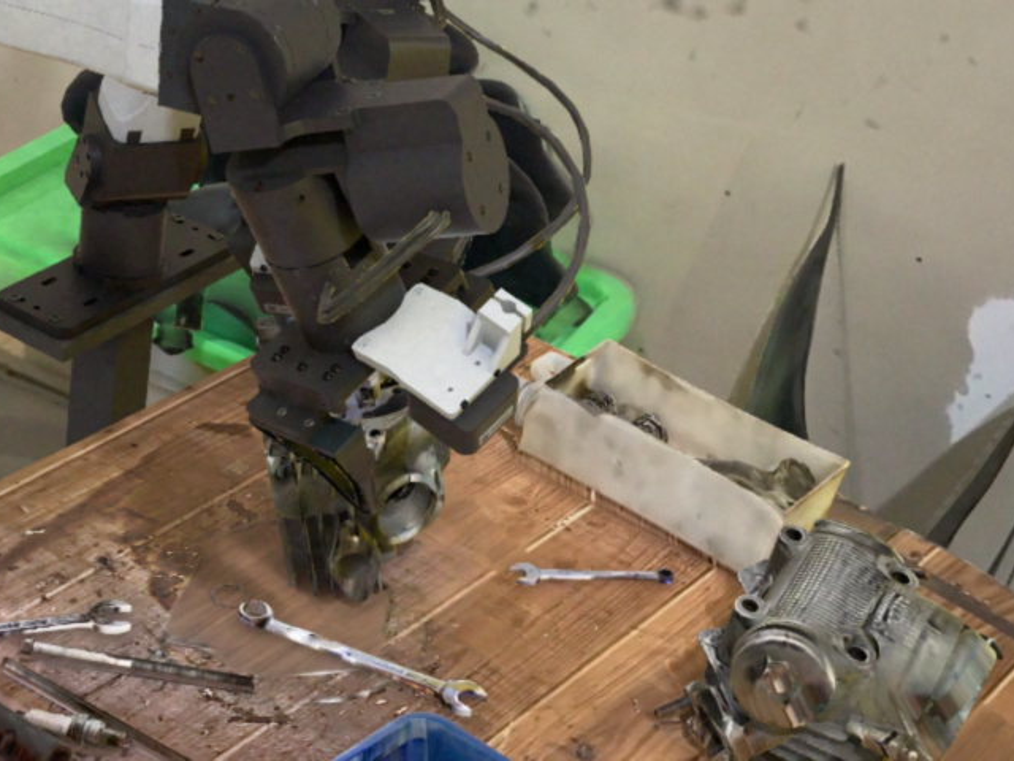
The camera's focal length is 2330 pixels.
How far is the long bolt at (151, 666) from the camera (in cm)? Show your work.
Real span ≈ 13.6 cm
Endpoints: (20, 644), (251, 683)
Apparent span = √((251 − 20)² + (683 − 644)²) = 234 px
Depth = focal length × real span ÷ apparent span = 2330 × 13.6 ÷ 234 = 135.4 cm
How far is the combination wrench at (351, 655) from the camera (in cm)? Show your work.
Real span ≈ 14.7 cm
Endpoints: (237, 611), (461, 697)
Apparent span = √((461 − 237)² + (697 − 611)²) = 240 px
Depth = focal length × real span ÷ apparent span = 2330 × 14.7 ÷ 240 = 142.7 cm
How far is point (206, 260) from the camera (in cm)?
176.4
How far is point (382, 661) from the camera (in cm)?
139.7
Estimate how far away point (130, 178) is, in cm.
163.5
